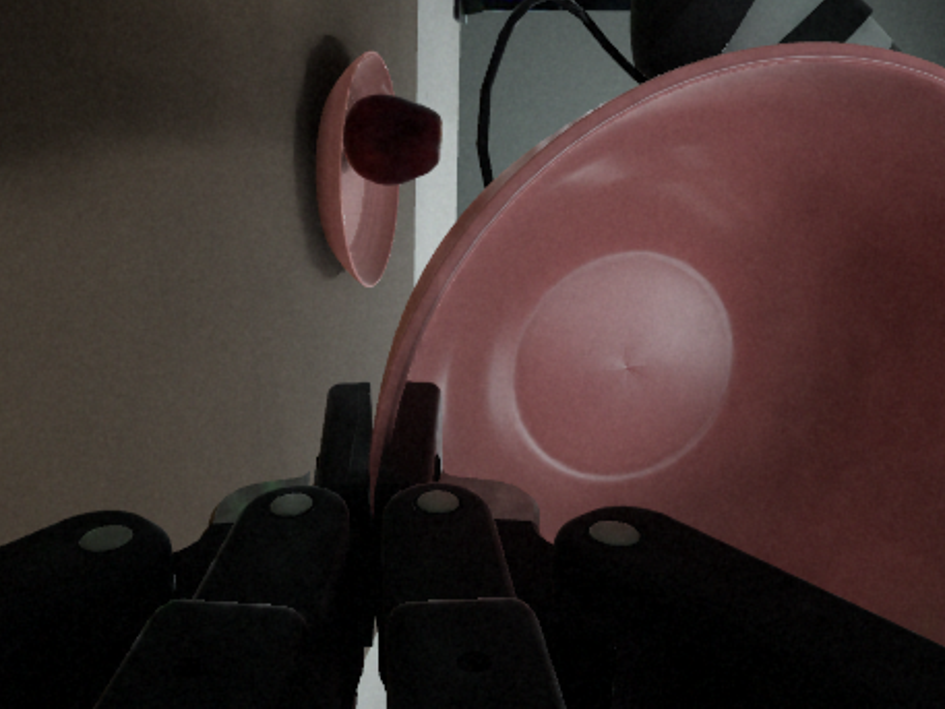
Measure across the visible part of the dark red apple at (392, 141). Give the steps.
True span: about 7.4 cm
Edge pixels: (392, 95), (392, 186)
Span in pixels = 186 - 95 = 91 px
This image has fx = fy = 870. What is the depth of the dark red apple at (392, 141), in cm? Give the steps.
Depth = focal length * true span / span in pixels = 870 * 7.4 / 91 = 70.7 cm
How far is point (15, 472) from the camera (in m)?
0.354
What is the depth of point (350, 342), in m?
0.821
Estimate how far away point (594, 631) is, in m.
0.081
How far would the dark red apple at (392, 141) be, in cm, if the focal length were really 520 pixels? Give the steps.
Depth = focal length * true span / span in pixels = 520 * 7.4 / 91 = 42.3 cm
